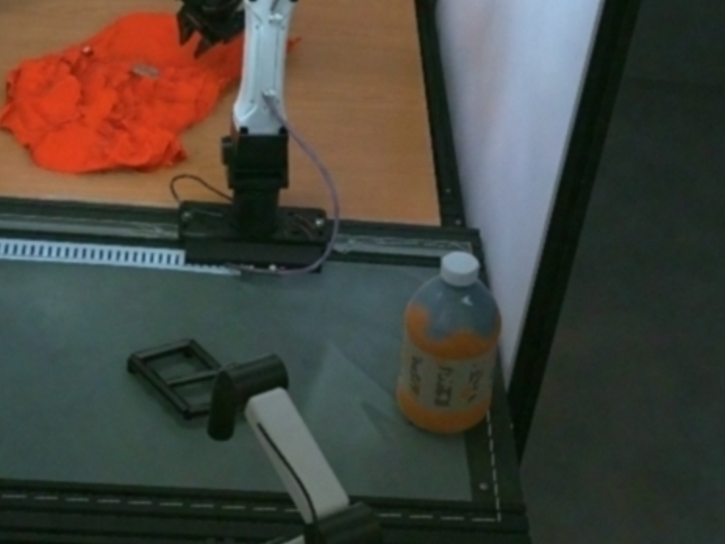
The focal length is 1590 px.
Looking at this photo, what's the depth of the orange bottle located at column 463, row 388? 1.86 m.
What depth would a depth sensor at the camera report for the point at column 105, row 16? 2.57 m.
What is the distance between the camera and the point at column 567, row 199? 1.85 m.
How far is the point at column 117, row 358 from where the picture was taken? 1.95 m.
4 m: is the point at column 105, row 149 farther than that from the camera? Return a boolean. False
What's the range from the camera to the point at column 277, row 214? 2.14 m.
